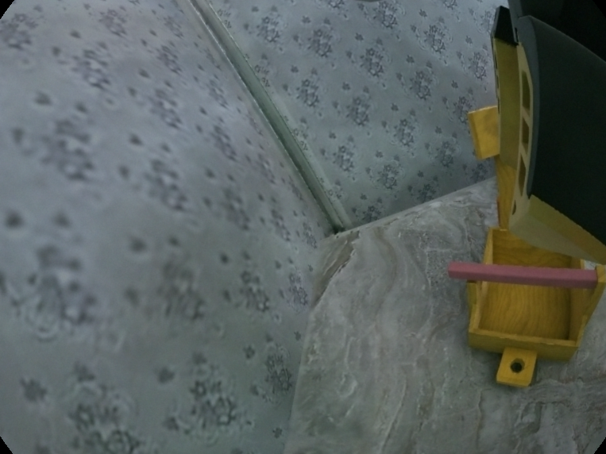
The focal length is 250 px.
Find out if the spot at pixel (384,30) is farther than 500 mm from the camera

No.

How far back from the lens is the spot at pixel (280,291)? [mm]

280 mm.

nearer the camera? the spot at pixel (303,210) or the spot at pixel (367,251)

The spot at pixel (367,251).

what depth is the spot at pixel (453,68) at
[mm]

305 mm.

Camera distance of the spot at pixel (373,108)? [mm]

372 mm.

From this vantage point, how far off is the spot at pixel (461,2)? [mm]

233 mm.

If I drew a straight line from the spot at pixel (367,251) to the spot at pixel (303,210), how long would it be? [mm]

129 mm.

